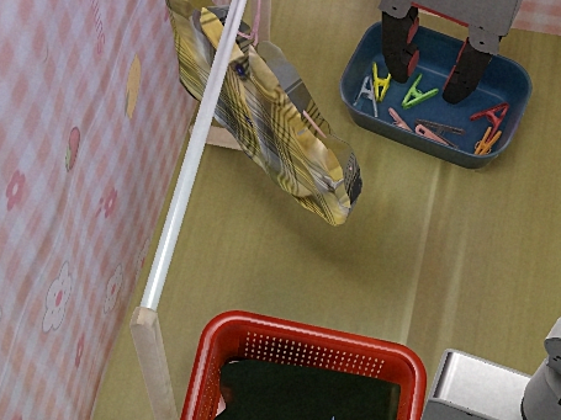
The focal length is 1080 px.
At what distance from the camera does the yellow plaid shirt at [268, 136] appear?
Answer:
1.25 metres
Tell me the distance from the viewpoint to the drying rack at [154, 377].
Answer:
1.00 metres
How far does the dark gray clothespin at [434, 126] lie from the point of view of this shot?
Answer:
1.51 metres
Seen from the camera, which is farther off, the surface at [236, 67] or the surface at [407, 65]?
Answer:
The surface at [407, 65]
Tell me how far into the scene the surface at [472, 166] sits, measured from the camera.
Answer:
1.46 metres
